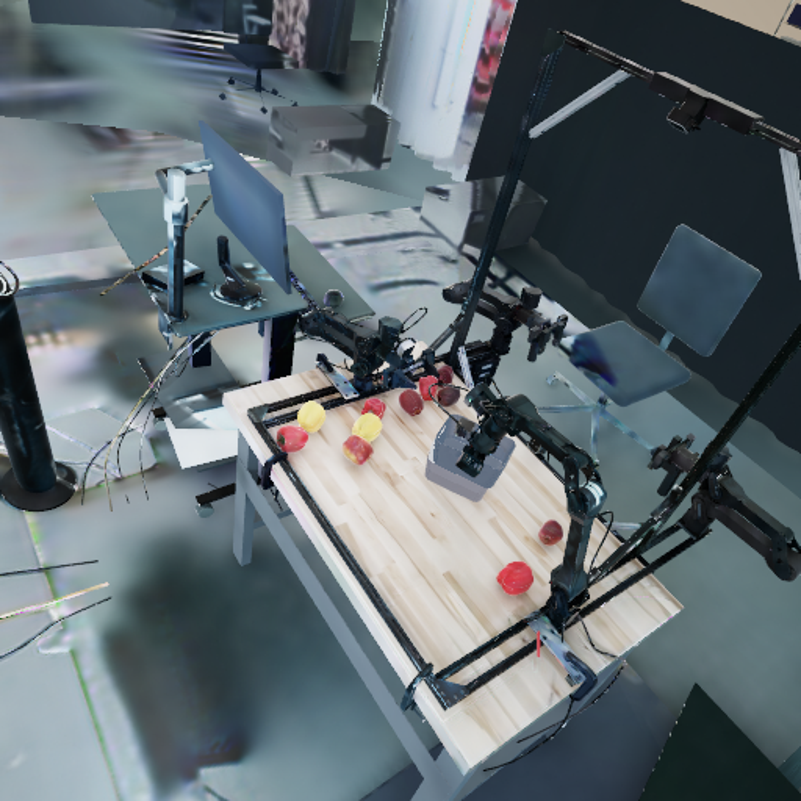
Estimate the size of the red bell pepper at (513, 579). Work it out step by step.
Actual span ≈ 8.8 cm
Edge pixels: (503, 590), (528, 565)
Span in pixels = √((528 - 503)² + (590 - 565)²) = 35 px
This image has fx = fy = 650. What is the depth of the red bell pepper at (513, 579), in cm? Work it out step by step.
Distance = focal length × actual span / span in pixels = 650 × 8.8 / 35 = 163.4 cm
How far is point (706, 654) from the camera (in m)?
2.62
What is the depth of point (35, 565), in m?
2.32
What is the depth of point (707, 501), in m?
1.82
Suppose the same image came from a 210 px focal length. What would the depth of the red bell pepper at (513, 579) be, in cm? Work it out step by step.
Distance = focal length × actual span / span in pixels = 210 × 8.8 / 35 = 52.8 cm
